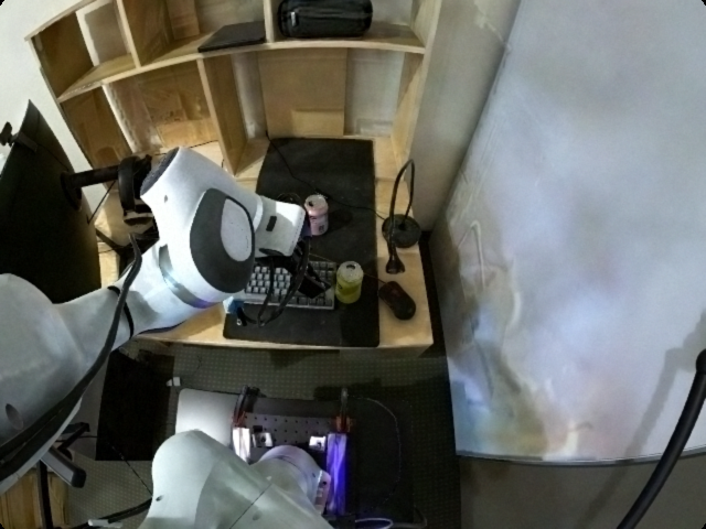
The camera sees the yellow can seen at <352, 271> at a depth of 69.2 cm.
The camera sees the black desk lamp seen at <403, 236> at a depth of 87.9 cm.
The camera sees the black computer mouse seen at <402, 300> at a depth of 75.5 cm.
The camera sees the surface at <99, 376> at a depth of 85.8 cm.
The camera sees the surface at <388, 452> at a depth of 62.1 cm.
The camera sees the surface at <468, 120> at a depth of 109.5 cm.
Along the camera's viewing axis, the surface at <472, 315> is 120.2 cm out.
